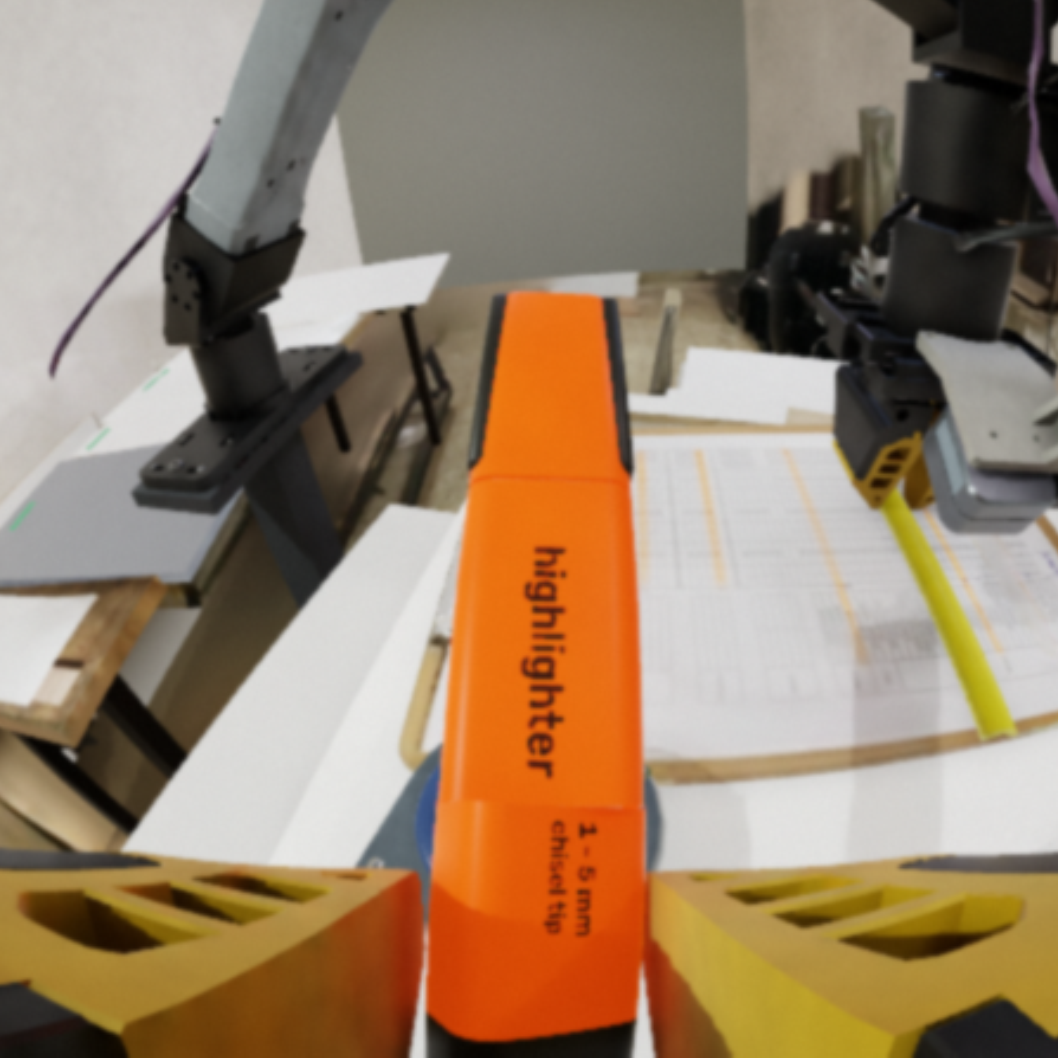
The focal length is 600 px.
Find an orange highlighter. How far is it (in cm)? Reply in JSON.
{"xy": [524, 687], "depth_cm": 6.8}
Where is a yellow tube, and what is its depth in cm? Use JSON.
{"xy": [926, 578], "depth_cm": 21.9}
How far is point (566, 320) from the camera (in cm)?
10.2
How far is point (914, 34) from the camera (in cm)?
16.9
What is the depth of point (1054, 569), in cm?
21.3
